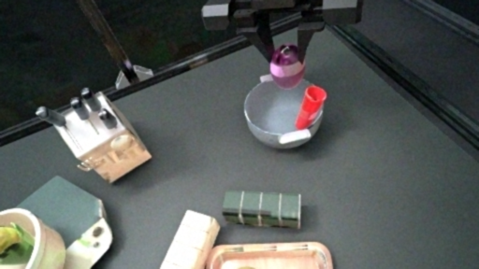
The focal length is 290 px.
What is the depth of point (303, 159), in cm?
43.7
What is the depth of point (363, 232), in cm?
36.2
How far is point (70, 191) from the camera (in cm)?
43.3
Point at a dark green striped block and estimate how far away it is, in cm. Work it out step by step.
Pixel: (276, 204)
Edges: (222, 207), (300, 211)
Size in pixels = √((300 - 222)² + (211 - 207)²) = 78 px
True size ≈ 9.7 cm
Distance from the camera = focal length · true size / size in pixels = 290 · 9.7 / 78 = 36.1 cm
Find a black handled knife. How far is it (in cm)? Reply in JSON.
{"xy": [46, 116], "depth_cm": 33.2}
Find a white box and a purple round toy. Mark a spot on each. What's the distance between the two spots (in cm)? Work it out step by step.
White box: pixel (185, 255), depth ≈ 34.5 cm
Purple round toy: pixel (289, 76), depth ≈ 39.5 cm
Difference in the image plane ≈ 25.8 cm
Depth difference = 39.5 - 34.5 = 5.0 cm
Straight-line distance = √(difference in the image plane² + depth difference²) = √(25.8² + 5.0²) = 26.3 cm
